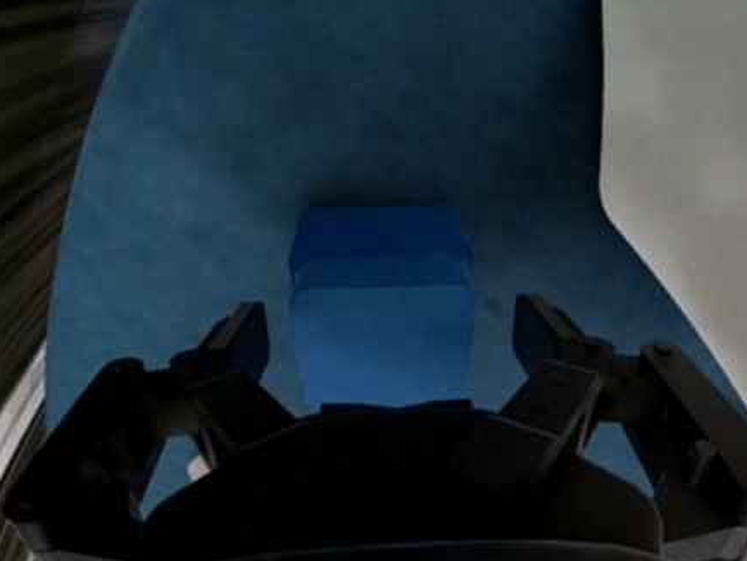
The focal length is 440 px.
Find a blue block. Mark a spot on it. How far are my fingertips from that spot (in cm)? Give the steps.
Where the fingertips would meet: at (390, 318), depth ≈ 15.3 cm
Blue block: at (409, 346), depth ≈ 14.9 cm
Forward = object depth - fingertip depth = 14.9 - 15.3 = -0.4 cm
Right of the fingertips ≈ 0.6 cm
Down from the fingertips ≈ 0.9 cm
Straight-line distance = √(forward² + right² + down²) = √((-0.4)² + 0.6² + 0.9²) = 1.2 cm
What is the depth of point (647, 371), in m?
0.091
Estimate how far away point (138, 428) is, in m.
0.096
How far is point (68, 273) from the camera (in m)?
0.193
